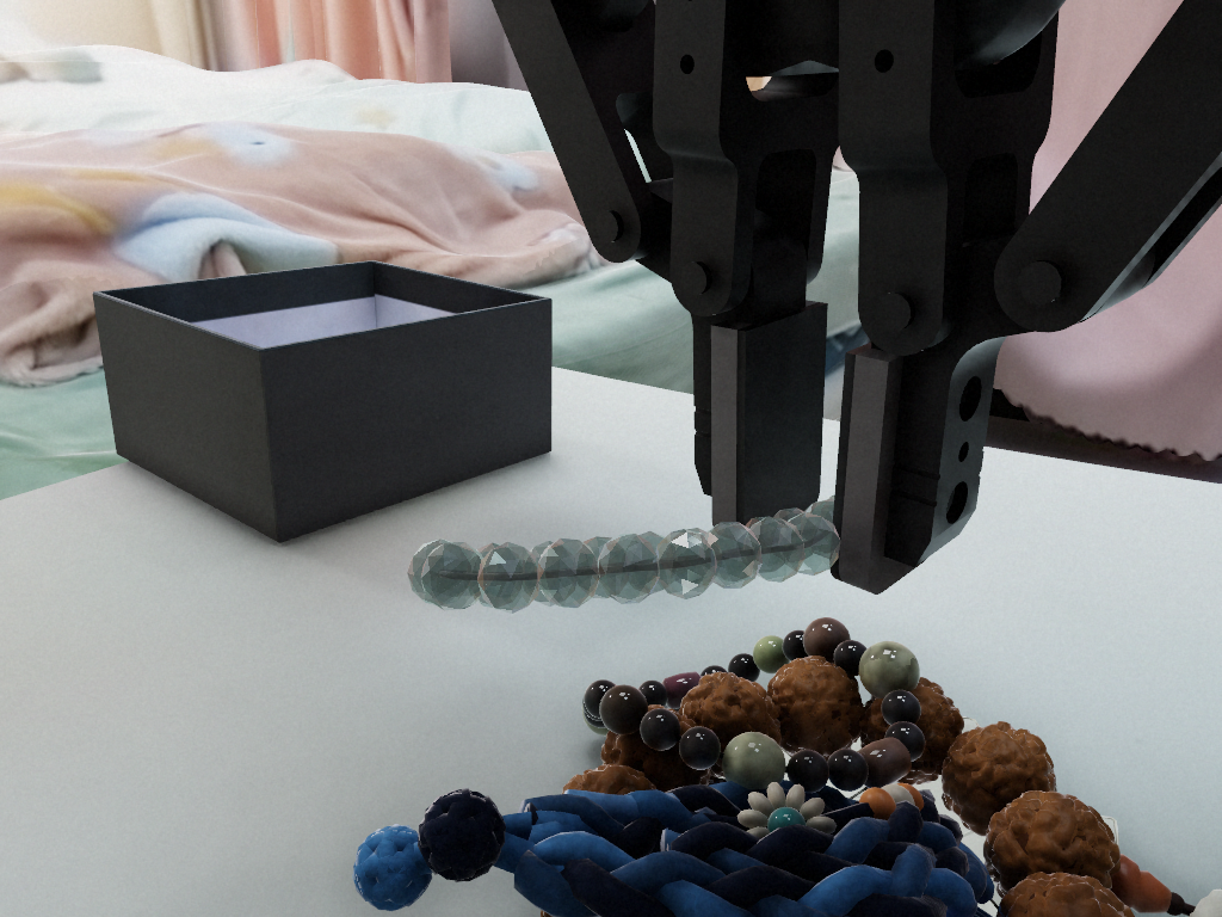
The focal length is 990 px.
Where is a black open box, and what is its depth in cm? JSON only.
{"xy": [248, 414], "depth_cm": 28.4}
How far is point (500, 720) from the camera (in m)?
0.213
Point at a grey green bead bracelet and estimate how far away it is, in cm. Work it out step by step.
Location: (655, 565)
Edges: (410, 585), (840, 538)
Size in the image = √((840 − 410)² + (585 − 538)²) = 433 px
True size ≈ 6.0 cm
Depth = focal length × true size ÷ size in the image = 990 × 6.0 ÷ 433 = 13.7 cm
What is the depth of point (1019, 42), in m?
0.123
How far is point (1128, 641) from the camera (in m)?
0.248
